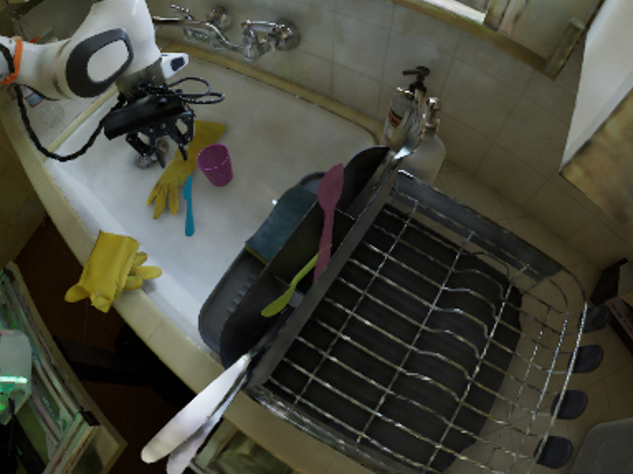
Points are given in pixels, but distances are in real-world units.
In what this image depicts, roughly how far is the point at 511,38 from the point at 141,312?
65.7 centimetres

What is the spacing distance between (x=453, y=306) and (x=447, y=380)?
102mm

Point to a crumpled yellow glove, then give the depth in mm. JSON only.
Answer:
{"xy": [123, 261], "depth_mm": 448}

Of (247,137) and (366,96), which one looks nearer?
(366,96)

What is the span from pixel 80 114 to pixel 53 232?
1404mm

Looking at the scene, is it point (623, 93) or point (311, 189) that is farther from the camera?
point (311, 189)

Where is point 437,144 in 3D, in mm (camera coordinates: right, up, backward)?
(157, 126, -399)

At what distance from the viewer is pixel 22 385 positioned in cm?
42.6

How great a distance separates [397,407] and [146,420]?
1327 mm

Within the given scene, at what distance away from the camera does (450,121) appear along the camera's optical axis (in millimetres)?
492

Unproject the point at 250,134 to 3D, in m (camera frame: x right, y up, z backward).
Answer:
(-0.177, 0.270, -0.820)

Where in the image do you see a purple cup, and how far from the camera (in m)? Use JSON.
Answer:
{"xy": [222, 172], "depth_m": 0.707}

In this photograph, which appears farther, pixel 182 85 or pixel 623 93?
pixel 182 85

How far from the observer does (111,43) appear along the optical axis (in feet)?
1.063

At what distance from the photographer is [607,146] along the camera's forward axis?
3.76 inches

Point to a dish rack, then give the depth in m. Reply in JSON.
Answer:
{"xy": [380, 350], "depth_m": 0.379}

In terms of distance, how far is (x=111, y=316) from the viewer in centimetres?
136.9

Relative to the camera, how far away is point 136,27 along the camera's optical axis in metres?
0.356

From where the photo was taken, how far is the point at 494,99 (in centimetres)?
40.2

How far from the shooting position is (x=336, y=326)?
39.3cm
